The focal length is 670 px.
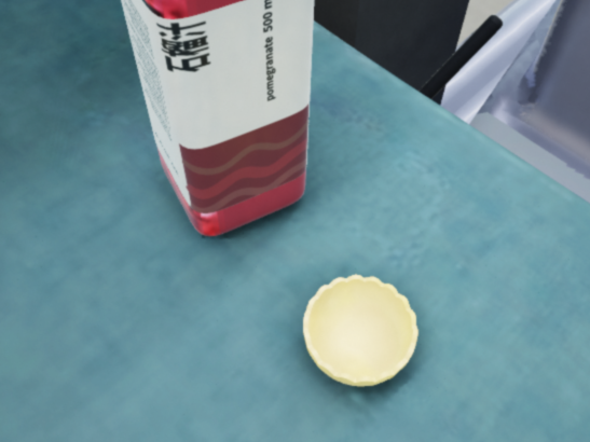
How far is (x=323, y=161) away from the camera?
34.9cm

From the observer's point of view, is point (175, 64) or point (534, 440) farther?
point (534, 440)

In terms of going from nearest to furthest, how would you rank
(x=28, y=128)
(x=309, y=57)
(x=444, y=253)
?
(x=309, y=57) < (x=444, y=253) < (x=28, y=128)

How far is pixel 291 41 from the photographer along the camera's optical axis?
239 millimetres

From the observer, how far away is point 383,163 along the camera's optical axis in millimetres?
348

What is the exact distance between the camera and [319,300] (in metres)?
0.288

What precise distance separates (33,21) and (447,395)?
318 mm

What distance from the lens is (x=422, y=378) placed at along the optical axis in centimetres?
28.6

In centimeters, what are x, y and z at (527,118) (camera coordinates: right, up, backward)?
(19.6, 8.7, -56.0)

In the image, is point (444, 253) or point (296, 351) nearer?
point (296, 351)

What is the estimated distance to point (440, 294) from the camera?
1.008ft

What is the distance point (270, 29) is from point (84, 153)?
159mm

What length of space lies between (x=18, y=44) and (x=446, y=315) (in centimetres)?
28.6

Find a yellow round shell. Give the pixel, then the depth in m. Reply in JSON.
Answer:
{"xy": [366, 313], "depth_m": 0.298}

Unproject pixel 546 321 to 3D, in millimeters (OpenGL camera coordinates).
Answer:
(112, -45, -301)

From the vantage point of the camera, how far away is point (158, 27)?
0.702 ft

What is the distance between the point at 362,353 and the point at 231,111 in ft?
0.383

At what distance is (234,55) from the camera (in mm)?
231
